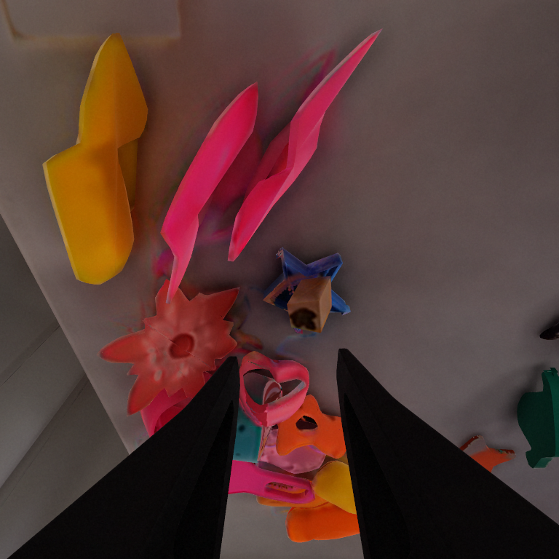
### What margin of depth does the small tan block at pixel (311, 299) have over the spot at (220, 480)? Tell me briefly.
Roughly 4.7 centimetres.

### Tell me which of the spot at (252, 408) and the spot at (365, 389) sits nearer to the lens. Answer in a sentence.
The spot at (365, 389) is nearer.

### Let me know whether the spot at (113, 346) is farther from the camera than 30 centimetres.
no

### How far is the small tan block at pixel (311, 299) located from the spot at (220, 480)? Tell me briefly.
roughly 7.6 centimetres

